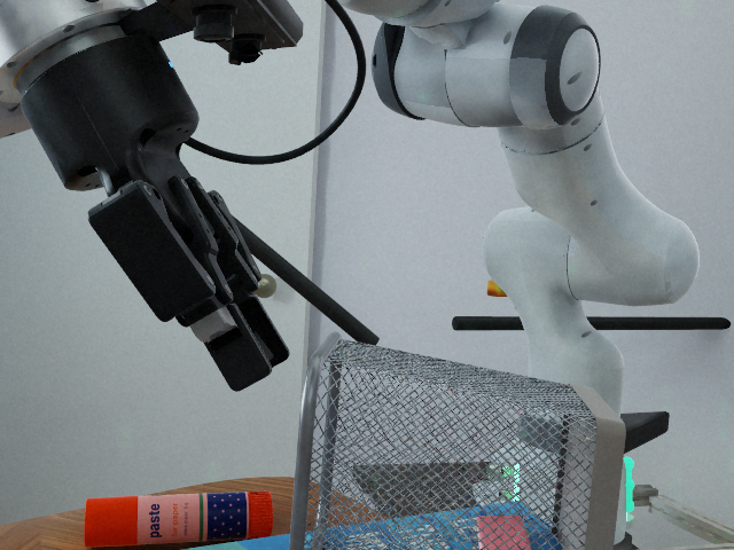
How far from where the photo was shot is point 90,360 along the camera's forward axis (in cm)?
193.9

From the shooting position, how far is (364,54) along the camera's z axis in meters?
0.485

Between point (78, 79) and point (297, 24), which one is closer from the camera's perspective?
point (78, 79)

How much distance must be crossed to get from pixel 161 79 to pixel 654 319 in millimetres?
1308

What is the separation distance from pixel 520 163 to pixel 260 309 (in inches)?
20.33

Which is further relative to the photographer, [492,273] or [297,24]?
[492,273]

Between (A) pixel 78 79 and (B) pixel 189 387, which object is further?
(B) pixel 189 387

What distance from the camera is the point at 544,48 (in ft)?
2.336

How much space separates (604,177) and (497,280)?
208mm

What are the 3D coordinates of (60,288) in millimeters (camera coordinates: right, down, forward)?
(-679, 29, 1944)

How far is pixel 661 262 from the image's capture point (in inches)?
37.15

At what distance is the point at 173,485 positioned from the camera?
1.910 meters

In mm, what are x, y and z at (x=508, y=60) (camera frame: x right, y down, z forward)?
(118, -179, 729)

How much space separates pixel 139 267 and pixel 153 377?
5.190ft

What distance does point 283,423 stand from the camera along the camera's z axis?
183.1 cm

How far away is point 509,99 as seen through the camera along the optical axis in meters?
0.742

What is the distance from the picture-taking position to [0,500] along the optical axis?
6.661ft
